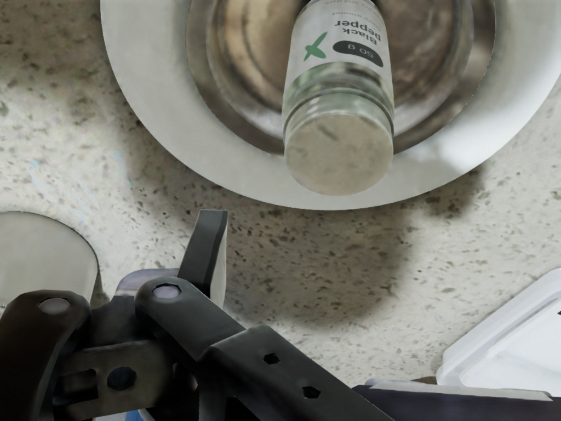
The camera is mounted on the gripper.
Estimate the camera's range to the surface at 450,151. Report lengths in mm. 357 millimetres.
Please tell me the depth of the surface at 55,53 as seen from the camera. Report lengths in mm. 340 millimetres.
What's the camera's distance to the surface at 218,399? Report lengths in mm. 98 millimetres.
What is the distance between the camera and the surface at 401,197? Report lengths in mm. 379 millimetres.
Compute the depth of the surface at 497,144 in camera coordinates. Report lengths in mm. 350 millimetres.
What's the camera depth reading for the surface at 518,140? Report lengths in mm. 374 millimetres.
